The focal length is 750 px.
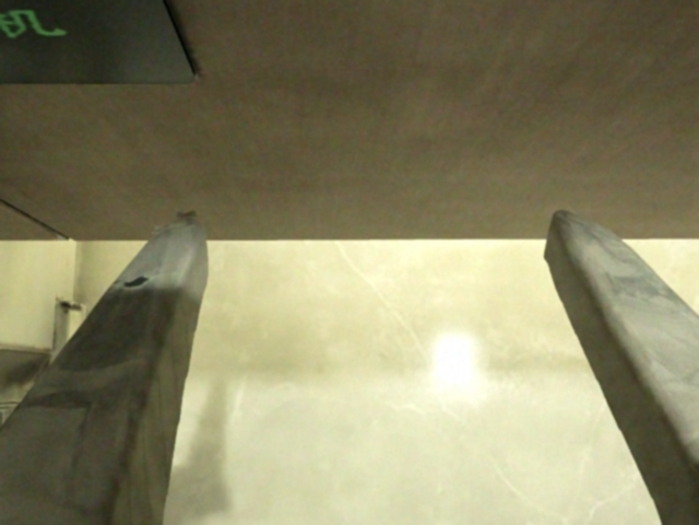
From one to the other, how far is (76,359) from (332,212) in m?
0.250

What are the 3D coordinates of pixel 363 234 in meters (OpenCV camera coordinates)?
(0.007, -0.014, 0.386)

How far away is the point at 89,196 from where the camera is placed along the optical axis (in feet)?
0.992

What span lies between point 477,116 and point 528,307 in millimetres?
425

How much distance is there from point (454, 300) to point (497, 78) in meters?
0.439

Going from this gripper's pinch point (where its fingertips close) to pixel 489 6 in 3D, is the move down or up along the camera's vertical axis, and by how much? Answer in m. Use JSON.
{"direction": "up", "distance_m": 0.047}

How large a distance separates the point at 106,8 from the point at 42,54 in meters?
0.029

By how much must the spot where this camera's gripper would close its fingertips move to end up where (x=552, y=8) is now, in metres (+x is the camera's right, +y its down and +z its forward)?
(0.037, -0.047, 0.027)

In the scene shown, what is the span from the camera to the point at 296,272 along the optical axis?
616 mm

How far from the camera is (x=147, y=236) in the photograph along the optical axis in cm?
38.7

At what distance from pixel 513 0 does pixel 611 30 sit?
27 millimetres

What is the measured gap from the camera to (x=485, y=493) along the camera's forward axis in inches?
23.38

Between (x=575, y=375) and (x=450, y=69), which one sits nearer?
(x=450, y=69)

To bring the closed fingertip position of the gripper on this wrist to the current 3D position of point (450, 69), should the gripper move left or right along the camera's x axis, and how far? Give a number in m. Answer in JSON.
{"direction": "right", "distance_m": 0.020}

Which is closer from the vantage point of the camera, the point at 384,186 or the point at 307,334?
the point at 384,186

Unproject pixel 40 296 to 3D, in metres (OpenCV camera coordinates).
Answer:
(-0.222, 0.025, 0.538)

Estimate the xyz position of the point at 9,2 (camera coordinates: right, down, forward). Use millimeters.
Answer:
(-66, -50, 145)

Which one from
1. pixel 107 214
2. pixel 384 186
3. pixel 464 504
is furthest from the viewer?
pixel 464 504

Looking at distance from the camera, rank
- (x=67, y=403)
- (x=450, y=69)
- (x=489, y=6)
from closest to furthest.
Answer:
(x=67, y=403) < (x=489, y=6) < (x=450, y=69)

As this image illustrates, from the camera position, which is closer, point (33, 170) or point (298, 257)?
point (33, 170)

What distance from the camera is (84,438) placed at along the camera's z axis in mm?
78

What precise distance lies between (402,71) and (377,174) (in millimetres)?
92

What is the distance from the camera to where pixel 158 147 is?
241 mm

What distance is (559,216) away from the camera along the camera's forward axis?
0.125 metres

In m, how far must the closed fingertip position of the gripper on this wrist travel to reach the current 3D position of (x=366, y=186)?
0.167

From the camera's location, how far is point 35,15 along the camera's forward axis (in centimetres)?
15.1

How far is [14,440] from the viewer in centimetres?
7.8
